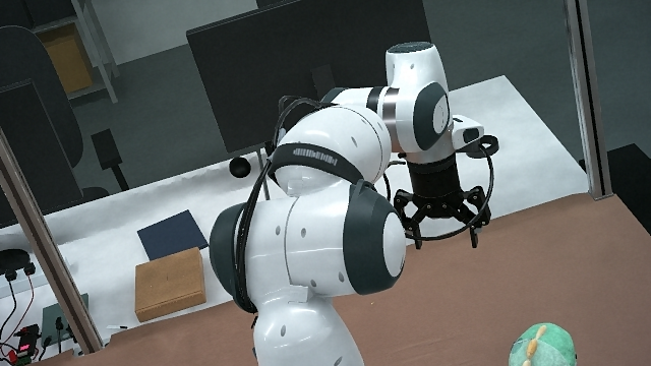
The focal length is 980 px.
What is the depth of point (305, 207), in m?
1.042
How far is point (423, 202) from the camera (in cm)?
156.2
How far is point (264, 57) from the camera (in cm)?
250.7
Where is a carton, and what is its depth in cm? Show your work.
Position in the image: (155, 289)
Endpoints: (135, 295), (204, 273)
Apparent size = √((204 - 135)² + (295 - 273)²) = 72 px
Actual size ≈ 16.8 cm
Depth = focal length · actual size / apparent size = 980 · 16.8 / 72 = 228.7 cm
